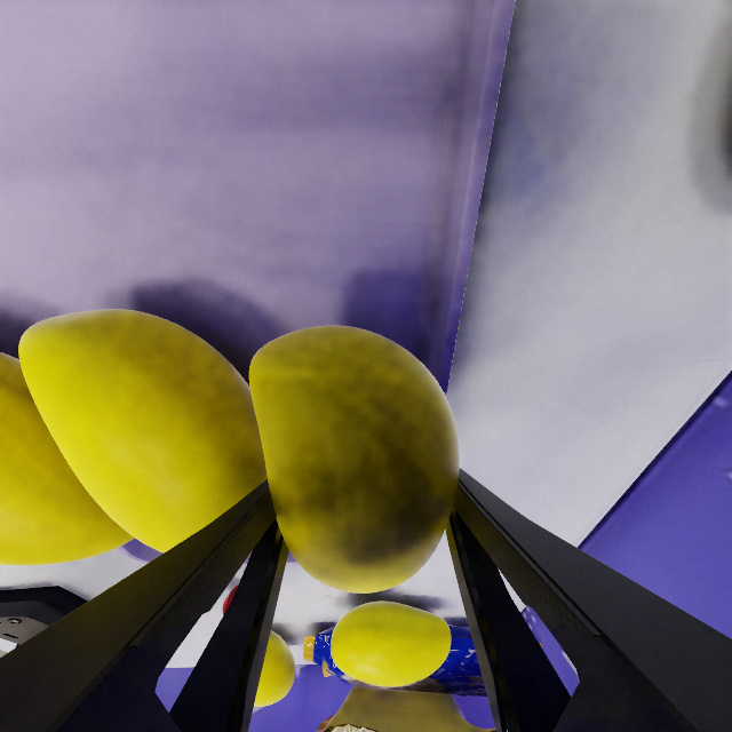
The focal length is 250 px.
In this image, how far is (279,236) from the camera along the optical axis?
8.7 centimetres

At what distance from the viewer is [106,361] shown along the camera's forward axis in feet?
0.21

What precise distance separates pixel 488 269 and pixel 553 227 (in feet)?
0.08

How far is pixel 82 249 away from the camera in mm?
88

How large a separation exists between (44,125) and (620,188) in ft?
0.57

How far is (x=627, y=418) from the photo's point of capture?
136 millimetres

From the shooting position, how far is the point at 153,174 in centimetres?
7.7

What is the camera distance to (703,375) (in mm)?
122

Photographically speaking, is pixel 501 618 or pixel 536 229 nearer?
pixel 501 618

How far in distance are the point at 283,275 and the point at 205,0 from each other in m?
0.06

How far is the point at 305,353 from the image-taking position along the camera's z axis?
5.4cm

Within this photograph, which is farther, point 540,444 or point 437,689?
point 437,689

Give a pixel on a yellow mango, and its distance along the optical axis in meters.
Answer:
(368, 492), 0.057 meters

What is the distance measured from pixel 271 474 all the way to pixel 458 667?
1.260ft

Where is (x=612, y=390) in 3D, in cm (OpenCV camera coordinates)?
(12.2, 1.2, 12.6)

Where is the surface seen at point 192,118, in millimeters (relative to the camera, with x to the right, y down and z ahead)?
(-48, -69, 71)

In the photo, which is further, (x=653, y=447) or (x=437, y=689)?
(x=437, y=689)

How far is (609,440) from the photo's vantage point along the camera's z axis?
0.14m
